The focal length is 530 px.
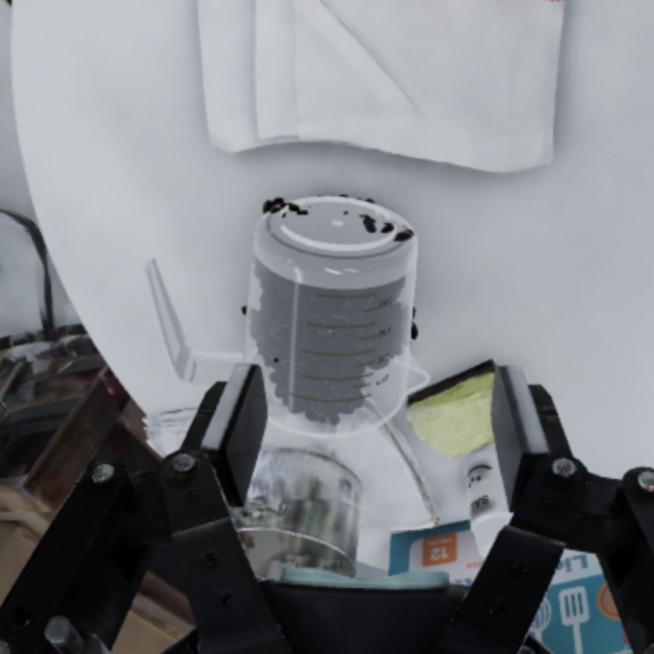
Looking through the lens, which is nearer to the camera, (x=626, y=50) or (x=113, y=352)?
(x=626, y=50)

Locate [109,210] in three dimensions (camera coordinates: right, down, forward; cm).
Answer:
(-12.0, -6.1, 27.0)

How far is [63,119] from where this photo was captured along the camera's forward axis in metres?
0.239

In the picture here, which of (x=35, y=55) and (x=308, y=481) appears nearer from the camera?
(x=35, y=55)

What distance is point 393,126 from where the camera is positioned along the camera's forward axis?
0.606 ft

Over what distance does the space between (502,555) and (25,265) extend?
2.159ft

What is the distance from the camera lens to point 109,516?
0.101 metres

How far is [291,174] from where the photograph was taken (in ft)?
0.785

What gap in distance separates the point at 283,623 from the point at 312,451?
27.3cm

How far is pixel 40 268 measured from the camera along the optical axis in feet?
1.706

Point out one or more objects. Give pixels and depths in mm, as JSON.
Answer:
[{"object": "clear measuring cup", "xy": [341, 317], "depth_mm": 200}]

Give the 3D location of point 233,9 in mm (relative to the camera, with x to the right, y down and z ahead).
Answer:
(-41, -123, 181)

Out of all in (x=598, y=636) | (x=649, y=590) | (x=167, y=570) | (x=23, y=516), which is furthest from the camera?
(x=167, y=570)

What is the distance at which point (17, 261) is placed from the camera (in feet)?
1.950

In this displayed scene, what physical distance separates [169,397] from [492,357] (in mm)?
220

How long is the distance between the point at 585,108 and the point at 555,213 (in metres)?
0.054

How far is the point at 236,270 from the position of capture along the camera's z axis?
0.921 ft

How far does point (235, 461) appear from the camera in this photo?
0.410 ft
